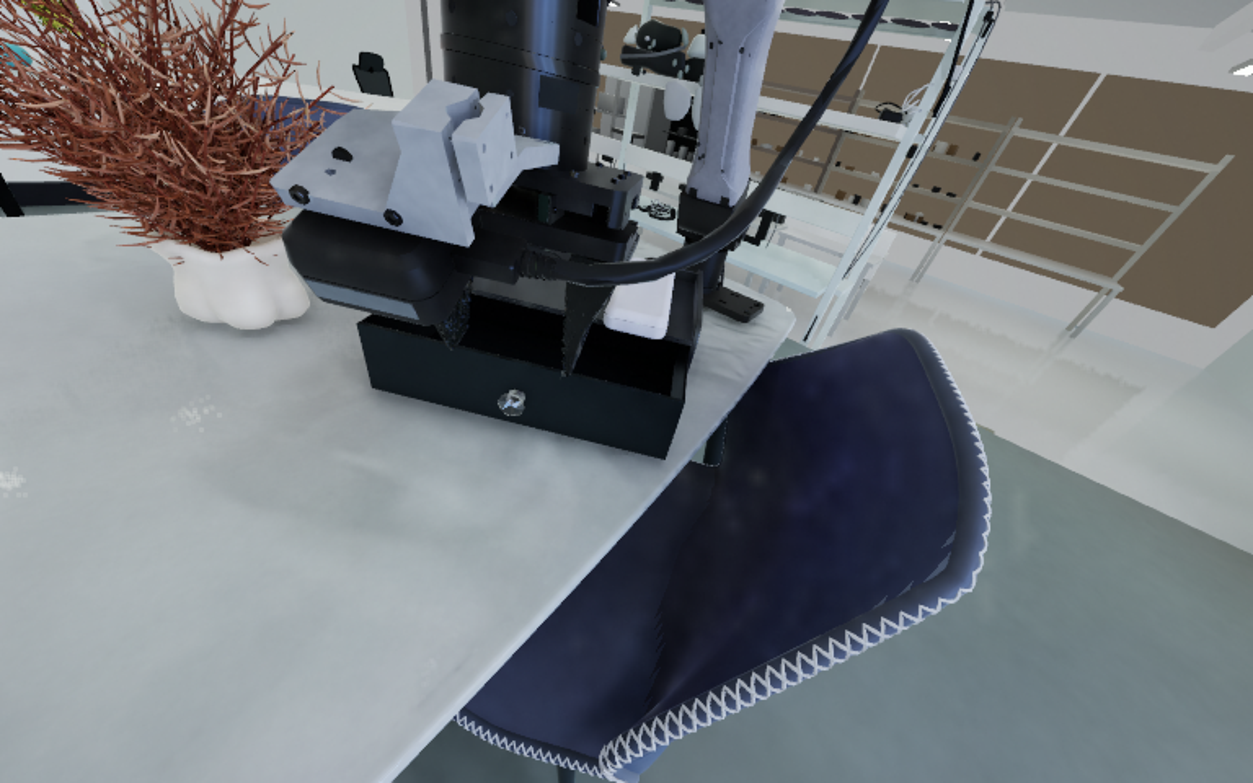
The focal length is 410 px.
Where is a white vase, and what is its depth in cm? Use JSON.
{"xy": [204, 276], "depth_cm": 31.2}
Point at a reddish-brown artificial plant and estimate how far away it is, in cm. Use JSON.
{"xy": [144, 186], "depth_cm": 27.7}
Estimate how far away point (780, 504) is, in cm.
41.2
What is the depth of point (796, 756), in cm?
77.2
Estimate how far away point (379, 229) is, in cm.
10.8
